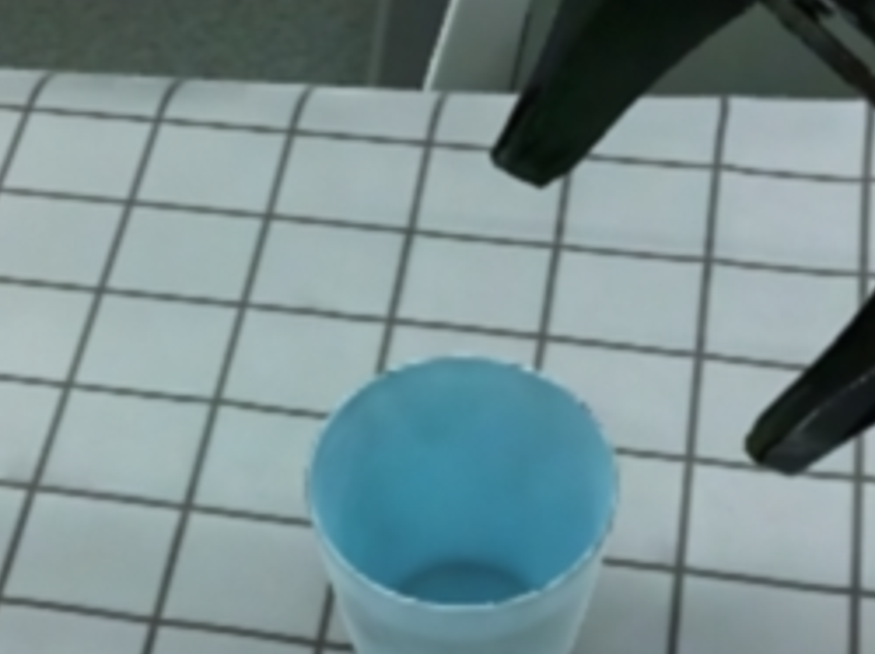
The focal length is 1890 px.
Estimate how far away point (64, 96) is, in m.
0.67
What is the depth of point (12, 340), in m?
0.60
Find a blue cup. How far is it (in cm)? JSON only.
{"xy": [488, 575], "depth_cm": 53.1}
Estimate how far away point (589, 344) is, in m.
0.58
